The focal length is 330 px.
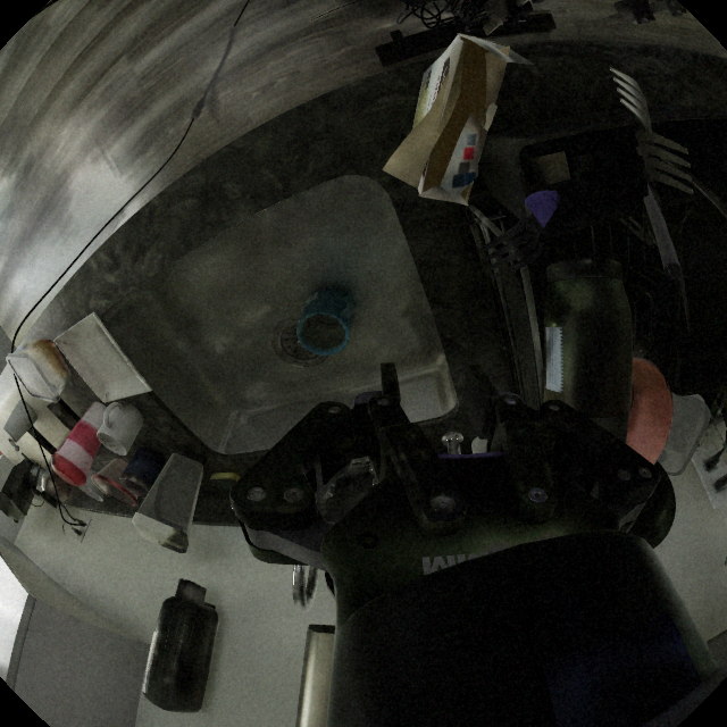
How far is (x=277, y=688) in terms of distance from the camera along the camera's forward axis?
1.173 feet

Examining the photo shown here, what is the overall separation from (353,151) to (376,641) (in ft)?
1.141

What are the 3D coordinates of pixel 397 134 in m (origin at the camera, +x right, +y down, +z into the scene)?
(0.032, -0.221, 0.265)

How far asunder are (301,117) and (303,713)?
61.7 cm

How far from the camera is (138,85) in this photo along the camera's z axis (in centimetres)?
71.4

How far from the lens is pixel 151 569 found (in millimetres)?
640

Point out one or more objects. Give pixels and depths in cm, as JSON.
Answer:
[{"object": "off-white rectangular slab", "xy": [94, 365], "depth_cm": 49.2}]

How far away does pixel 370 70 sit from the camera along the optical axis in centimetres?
75.0

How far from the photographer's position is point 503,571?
0.036 m

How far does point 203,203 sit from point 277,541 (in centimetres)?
36.7

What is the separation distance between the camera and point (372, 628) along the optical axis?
0.130 ft

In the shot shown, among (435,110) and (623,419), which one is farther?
(623,419)

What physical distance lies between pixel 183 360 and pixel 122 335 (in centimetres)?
16.0

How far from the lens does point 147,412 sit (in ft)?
1.899

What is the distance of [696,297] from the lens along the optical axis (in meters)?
0.201

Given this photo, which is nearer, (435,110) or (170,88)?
(435,110)

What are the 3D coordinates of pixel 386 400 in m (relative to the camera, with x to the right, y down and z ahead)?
(0.009, 0.014, 0.126)
